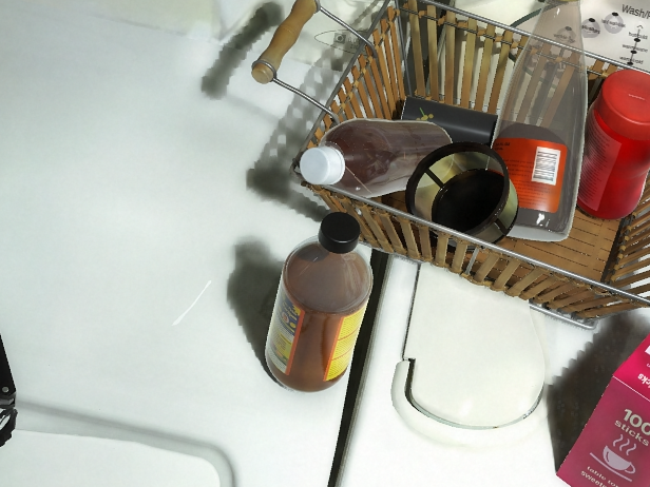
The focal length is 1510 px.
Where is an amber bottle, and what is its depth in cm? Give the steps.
Location: (332, 304)
Endpoints: (274, 304), (359, 327)
Size in the image = sqrt((359 - 274)**2 + (327 - 304)**2) = 88 px
True size ~ 6.9 cm
Distance from the camera = focal length * true size / size in the image = 1510 * 6.9 / 88 = 118.4 cm
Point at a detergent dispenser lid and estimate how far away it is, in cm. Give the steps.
Location: (456, 332)
Endpoints: (406, 338), (544, 363)
Size in the image = sqrt((544 - 406)**2 + (363 - 338)**2) = 140 px
True size ~ 11.7 cm
Distance from the camera = focal length * true size / size in the image = 1510 * 11.7 / 140 = 126.2 cm
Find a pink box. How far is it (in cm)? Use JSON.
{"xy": [632, 447], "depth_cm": 113.9}
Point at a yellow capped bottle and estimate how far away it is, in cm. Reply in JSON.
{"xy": [521, 136], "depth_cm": 129.9}
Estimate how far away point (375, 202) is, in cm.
122.6
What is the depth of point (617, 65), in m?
1.346
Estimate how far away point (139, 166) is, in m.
1.360
